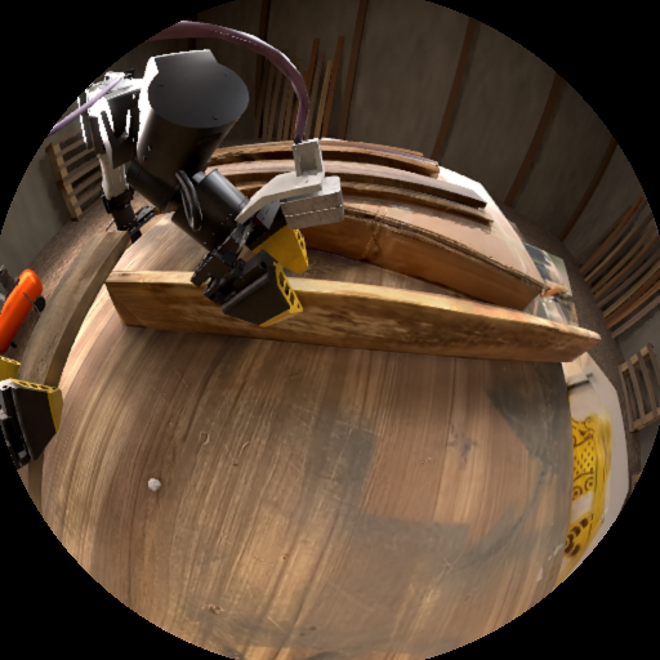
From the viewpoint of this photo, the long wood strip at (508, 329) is 10 inches away.
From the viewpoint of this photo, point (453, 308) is 9 inches away.
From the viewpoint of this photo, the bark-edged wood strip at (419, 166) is 19 inches away.
